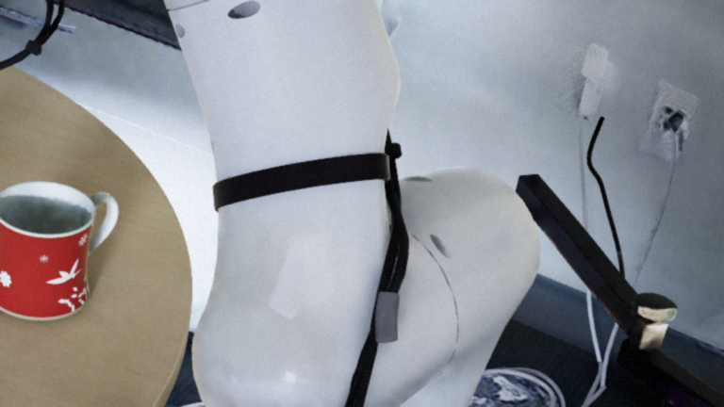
I need to know which of the red mug at (28,253) and pixel (107,34) is farther from the camera.
Answer:
Pixel (107,34).
Nearer to camera: pixel (459,140), or pixel (419,263)?
Answer:
Going with pixel (419,263).
Please identify which of pixel (264,142) and pixel (22,73) is nearest the camera.
Answer:
Closer: pixel (264,142)
How far does pixel (632,284) lie from the point of view of this shot?
Answer:
Estimated at 2.83 m.
